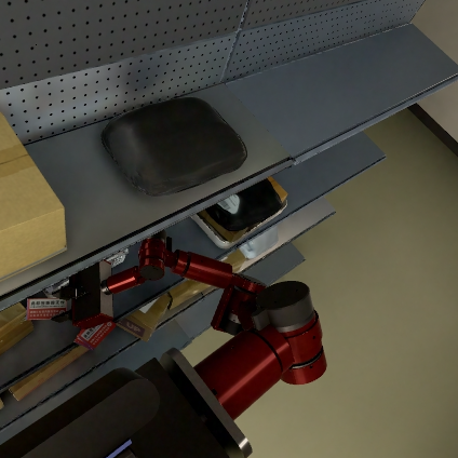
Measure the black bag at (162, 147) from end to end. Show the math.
Physical span ≈ 26.6 cm
Endpoints: (116, 163), (229, 126)
Apparent span = √((229 − 116)² + (163 − 126)²) = 119 px
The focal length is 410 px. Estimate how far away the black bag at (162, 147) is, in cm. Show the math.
Distance from the camera = focal length × physical span ÷ apparent span = 410 × 26.6 ÷ 119 = 91.6 cm
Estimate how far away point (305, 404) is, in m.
2.362
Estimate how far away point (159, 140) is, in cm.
82.6
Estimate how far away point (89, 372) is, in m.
1.529
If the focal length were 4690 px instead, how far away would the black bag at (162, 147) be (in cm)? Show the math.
Distance from the camera = focal length × physical span ÷ apparent span = 4690 × 26.6 ÷ 119 = 1048.4 cm
